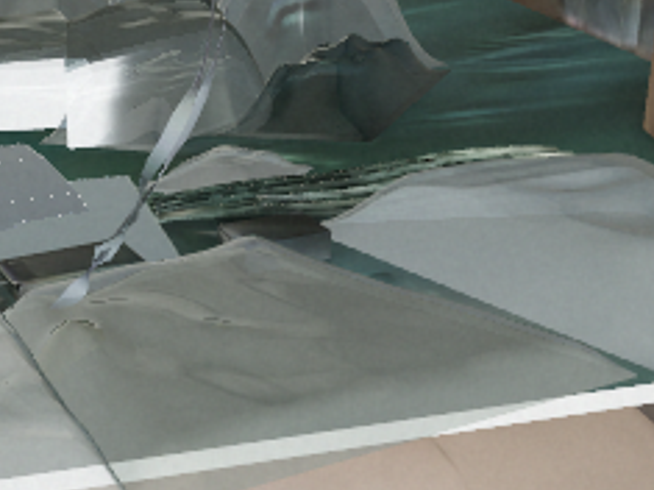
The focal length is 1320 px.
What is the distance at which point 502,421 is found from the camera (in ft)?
4.108

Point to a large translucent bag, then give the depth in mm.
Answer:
(271, 382), 1191 mm

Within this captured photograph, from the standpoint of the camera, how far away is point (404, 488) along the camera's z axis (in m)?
2.468

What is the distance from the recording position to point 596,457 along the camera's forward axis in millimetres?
2594

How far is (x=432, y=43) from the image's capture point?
2560 mm

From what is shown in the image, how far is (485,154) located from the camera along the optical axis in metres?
1.729
